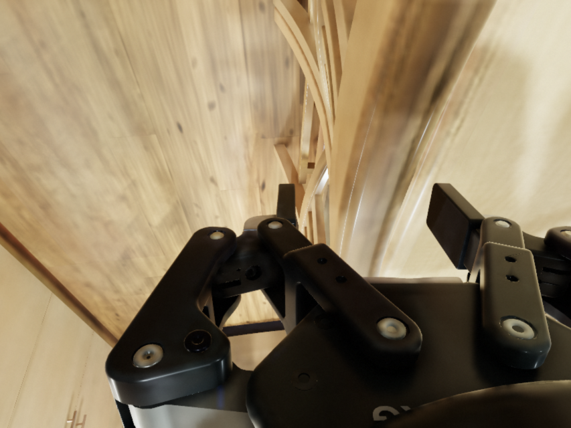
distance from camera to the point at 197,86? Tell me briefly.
1.045 m.
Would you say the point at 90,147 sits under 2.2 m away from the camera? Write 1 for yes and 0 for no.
1
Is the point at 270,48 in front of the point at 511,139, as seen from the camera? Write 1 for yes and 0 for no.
0
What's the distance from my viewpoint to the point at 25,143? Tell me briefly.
1.131 m or so.
